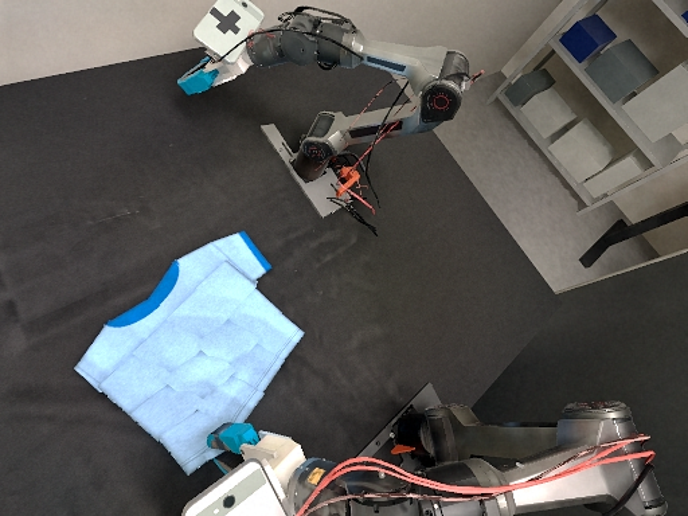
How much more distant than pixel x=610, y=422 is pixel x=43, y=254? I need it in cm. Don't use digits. Twenty-eight centimetres
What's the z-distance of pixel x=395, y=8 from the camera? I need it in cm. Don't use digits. One hundred twenty-seven centimetres
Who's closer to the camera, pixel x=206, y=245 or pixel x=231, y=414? Pixel x=231, y=414
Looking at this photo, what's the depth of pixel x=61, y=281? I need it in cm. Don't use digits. Sixty-one centimetres
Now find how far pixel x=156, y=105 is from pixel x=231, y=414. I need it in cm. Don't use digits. Sixty-nine centimetres
